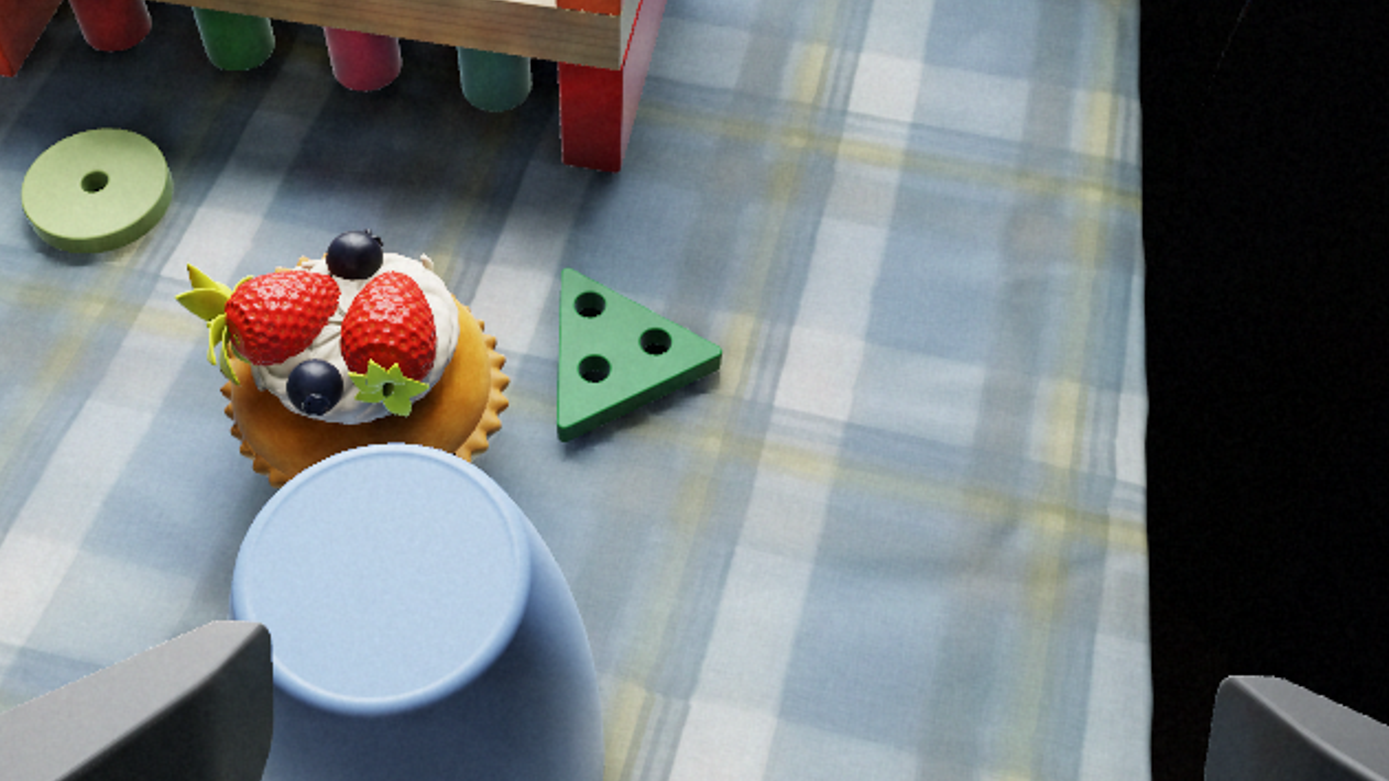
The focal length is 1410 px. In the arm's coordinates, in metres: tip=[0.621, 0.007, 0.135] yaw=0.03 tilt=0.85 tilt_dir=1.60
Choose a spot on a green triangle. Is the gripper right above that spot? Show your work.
Green triangle: at (613, 348)
Where the gripper would land: below the image
Offset right in the image ≈ -0.017 m
Offset up in the image ≈ 0.175 m
Image right, in the arm's axes = (cos(yaw), sin(yaw)) = (cos(0.03), sin(0.03)) = (1.000, 0.030)
Image up, in the arm's axes = (-sin(yaw), cos(yaw)) = (-0.030, 1.000)
Move = offset right × image right + offset up × image up = -0.017 × (1.000, 0.030) + 0.175 × (-0.030, 1.000) = (-0.022, 0.174) m
Target = tip + move = (0.621, 0.007) + (-0.022, 0.174) = (0.599, 0.181) m
Length of the move = √((-0.022)² + 0.174²) = 0.175 m
Lined up (within 0.02 m)? 0.175 ≥ 0.02, so no
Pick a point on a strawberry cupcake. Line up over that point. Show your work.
Strawberry cupcake: at (359, 355)
Where the gripper would land: below the image
Offset right in the image ≈ -0.071 m
Offset up in the image ≈ 0.129 m
Image right, in the arm's axes = (cos(yaw), sin(yaw)) = (cos(0.03), sin(0.03)) = (1.000, 0.030)
Image up, in the arm's axes = (-sin(yaw), cos(yaw)) = (-0.030, 1.000)
Move = offset right × image right + offset up × image up = -0.071 × (1.000, 0.030) + 0.129 × (-0.030, 1.000) = (-0.075, 0.127) m
Target = tip + move = (0.621, 0.007) + (-0.075, 0.127) = (0.546, 0.134) m
Length of the move = √((-0.075)² + 0.127²) = 0.147 m
Lined up before moving (within 0.02 m)? 0.147 ≥ 0.02, so no
